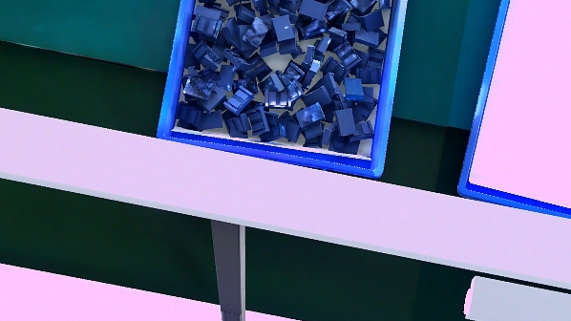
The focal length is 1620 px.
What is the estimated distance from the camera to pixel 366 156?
2.801 meters

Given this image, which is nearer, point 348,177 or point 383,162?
point 348,177

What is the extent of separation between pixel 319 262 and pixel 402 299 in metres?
0.156

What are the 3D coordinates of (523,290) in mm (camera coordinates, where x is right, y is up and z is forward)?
(238, -130, 1611)

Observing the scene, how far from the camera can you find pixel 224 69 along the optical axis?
280.5cm

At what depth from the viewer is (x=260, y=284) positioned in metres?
2.771

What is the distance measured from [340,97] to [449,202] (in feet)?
4.233

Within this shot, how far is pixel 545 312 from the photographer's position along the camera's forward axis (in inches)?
63.26

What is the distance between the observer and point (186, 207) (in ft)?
4.925

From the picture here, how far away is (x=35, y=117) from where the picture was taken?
151.8 cm

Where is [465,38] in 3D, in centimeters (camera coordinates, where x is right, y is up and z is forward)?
(32.0, 21.6, 287.1)

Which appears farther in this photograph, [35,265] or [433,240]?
[35,265]

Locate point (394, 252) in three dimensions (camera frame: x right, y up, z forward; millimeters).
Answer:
(103, -86, 1514)

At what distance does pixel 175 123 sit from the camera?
9.244 ft

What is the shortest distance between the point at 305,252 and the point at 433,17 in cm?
48.2

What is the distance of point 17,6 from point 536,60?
36.37 inches

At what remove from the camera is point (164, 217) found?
2.794 metres

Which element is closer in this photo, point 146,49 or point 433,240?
point 433,240

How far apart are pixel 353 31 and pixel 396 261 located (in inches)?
16.14

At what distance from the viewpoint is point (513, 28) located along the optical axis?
287.3 cm

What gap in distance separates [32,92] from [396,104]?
64.0 cm
